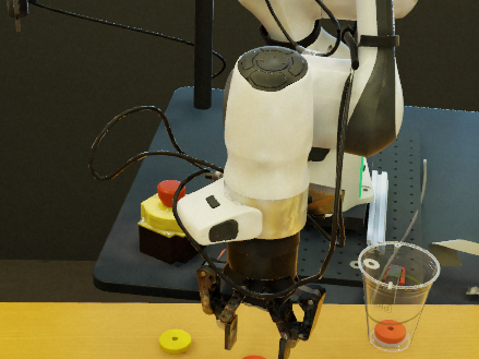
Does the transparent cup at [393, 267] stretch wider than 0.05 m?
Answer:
Yes.
